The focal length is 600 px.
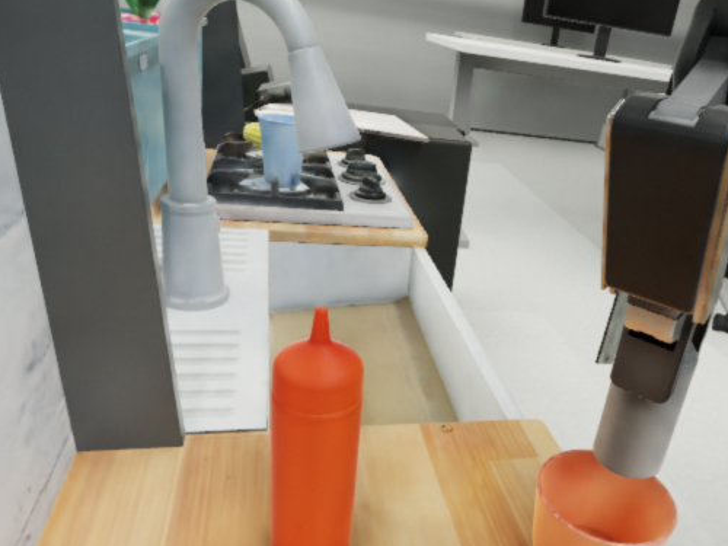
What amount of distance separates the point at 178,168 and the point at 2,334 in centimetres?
20.8

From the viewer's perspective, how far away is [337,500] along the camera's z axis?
22.8 centimetres

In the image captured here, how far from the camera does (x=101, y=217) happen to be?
266 millimetres

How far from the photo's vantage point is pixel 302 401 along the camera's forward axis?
211 millimetres

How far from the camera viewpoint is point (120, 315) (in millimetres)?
283

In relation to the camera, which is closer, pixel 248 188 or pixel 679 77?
pixel 679 77

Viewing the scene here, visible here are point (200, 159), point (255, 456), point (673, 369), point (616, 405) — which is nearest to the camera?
point (673, 369)

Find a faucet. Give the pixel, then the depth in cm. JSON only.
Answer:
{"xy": [203, 280], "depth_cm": 44.6}

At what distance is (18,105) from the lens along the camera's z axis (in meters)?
0.249

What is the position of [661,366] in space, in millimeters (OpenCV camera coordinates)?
(101, 31, 188)

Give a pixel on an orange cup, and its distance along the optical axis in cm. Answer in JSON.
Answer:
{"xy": [577, 521], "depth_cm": 26.1}

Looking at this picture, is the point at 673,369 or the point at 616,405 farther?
the point at 616,405

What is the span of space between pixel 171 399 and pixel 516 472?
0.175m

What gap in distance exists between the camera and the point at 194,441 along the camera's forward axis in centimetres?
31.7

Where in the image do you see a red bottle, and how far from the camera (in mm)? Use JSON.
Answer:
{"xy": [306, 444], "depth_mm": 216}

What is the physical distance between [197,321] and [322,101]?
17.2 centimetres

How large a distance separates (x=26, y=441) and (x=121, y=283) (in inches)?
2.81

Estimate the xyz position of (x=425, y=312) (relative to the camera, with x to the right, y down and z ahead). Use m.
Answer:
(0.064, 0.041, 0.590)

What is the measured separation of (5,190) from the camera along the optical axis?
0.805ft

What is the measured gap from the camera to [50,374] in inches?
10.97
